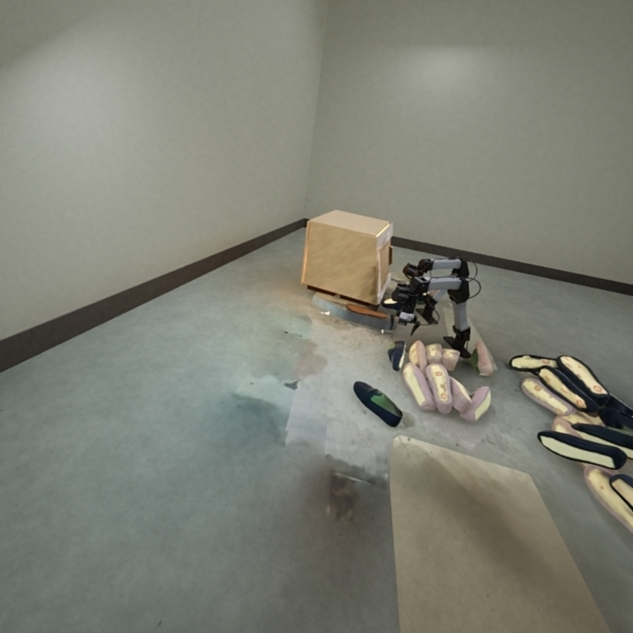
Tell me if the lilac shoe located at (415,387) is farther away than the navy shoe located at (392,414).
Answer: yes
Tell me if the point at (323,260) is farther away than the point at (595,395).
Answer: yes
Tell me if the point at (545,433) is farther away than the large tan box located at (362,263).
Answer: no
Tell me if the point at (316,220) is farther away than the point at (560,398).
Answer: yes
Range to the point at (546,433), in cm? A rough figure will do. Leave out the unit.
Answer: 107
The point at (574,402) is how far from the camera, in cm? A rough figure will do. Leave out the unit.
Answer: 117
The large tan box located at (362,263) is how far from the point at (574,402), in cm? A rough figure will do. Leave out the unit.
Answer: 115
